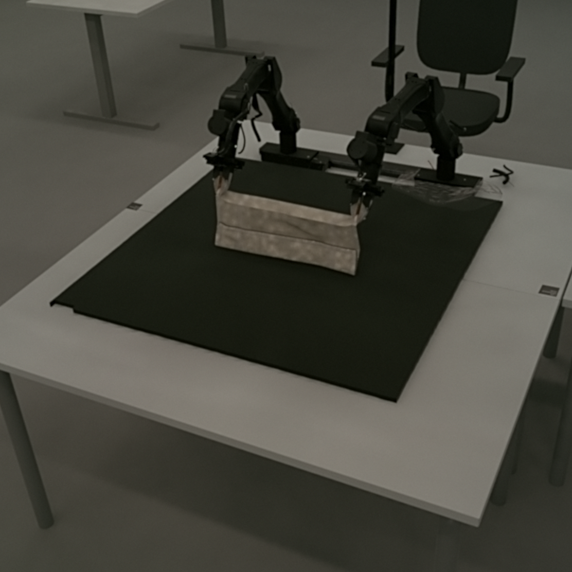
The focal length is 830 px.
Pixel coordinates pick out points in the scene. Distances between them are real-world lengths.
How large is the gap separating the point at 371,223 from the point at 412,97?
425 millimetres

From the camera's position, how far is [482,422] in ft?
5.98

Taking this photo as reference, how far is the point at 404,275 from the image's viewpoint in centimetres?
229.3

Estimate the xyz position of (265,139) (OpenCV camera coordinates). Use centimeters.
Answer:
(-7.8, -55.1, 313.3)

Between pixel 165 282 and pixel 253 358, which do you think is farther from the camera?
pixel 165 282

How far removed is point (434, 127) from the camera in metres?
2.48

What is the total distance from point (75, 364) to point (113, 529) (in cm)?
73.5

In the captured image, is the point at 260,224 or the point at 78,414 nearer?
the point at 260,224

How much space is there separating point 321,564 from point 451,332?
32.14 inches

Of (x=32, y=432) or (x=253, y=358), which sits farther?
(x=32, y=432)

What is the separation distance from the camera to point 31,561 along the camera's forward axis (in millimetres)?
2449

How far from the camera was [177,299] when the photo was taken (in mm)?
2248

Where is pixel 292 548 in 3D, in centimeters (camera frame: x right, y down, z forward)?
(2.1, 77.7, 245.1)

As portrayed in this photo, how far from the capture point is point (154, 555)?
8.031 ft

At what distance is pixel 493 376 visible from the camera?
1949mm

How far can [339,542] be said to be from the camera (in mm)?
2461

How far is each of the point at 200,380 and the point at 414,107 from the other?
96.4 cm
